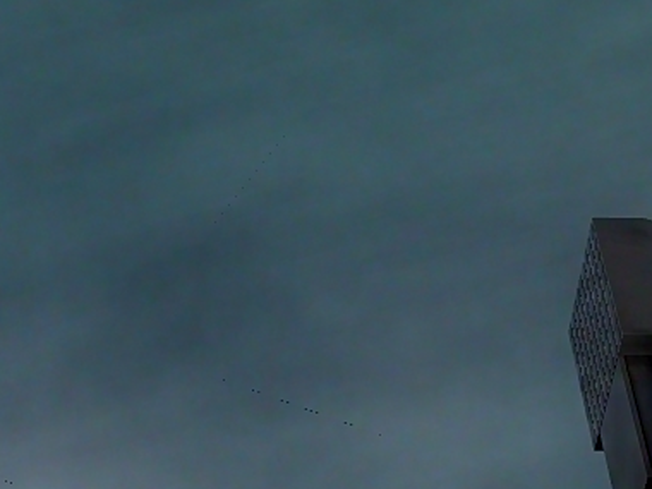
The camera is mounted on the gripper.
Give me the range from the camera to the spot at pixel <596, 340>. Answer in centimeters.
14.3
Roughly how far is the spot at pixel <407, 338> from the spot at pixel <371, 297> in the actual scene? Answer in centimeters.
0.8
Is the spot at pixel <407, 338> more distant from the camera than 30 cm?
No.
I'd like the distance from the camera to the spot at pixel <371, 297>. Answer in centimeters.
20.3
Looking at this photo, what's the depth of the spot at pixel <328, 414>? Answer in centimeters.
20.3
